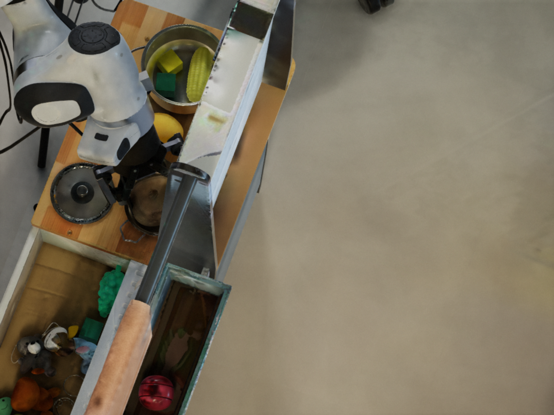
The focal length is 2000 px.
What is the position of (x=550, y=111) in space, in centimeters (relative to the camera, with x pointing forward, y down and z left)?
(375.9, -18.0, -51.4)

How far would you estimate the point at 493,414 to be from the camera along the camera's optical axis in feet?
11.761

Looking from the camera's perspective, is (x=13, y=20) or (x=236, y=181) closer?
(x=13, y=20)

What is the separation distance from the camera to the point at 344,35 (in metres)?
3.779

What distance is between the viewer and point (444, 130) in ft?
12.256

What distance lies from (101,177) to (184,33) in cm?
30.9

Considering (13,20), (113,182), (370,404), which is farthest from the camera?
(370,404)

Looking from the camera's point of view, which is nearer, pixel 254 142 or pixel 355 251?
pixel 254 142

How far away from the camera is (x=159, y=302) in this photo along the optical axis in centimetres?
286.5

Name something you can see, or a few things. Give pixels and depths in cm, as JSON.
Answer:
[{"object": "yellow block", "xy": [168, 66], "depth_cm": 309.3}, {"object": "orange toy", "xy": [24, 400], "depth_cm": 300.0}, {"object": "grey plush bear", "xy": [30, 344], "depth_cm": 303.7}]

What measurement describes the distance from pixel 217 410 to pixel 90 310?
52.4 cm

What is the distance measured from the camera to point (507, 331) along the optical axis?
11.911 feet

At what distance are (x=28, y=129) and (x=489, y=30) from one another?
891mm

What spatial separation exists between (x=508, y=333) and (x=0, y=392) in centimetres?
102.3

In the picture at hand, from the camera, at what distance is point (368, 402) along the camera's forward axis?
357.7 cm

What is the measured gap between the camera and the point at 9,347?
121.09 inches

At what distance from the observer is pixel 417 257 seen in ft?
12.011

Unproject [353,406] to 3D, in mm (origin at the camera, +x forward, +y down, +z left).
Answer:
(3574, 356, -137)
